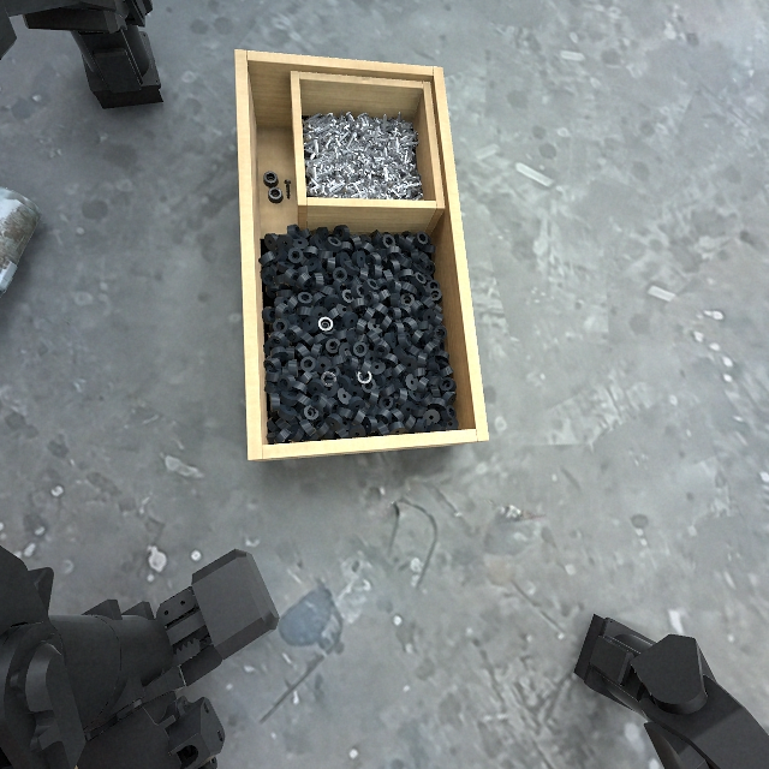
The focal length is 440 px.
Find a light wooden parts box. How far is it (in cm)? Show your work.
Pixel: (255, 88)
Opposite edges: (241, 255), (464, 246)
Span in the image = sqrt((464 - 241)**2 + (255 - 246)**2) = 223 px
True span ~ 19.3 cm
Depth = focal length * true span / span in the image = 440 * 19.3 / 223 = 38.1 cm
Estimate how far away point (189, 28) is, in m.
0.481
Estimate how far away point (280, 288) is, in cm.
41.6
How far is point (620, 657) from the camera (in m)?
0.381
